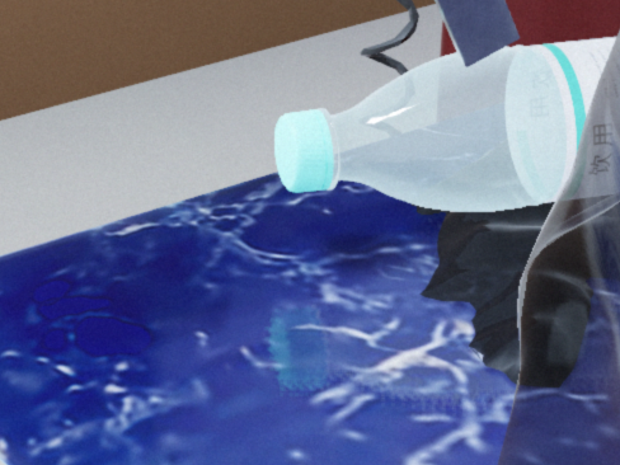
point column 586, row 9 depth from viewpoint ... 1379 mm
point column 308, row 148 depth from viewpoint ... 853 mm
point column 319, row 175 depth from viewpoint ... 858 mm
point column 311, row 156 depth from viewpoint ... 854 mm
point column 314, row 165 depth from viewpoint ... 855 mm
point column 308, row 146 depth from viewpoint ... 853 mm
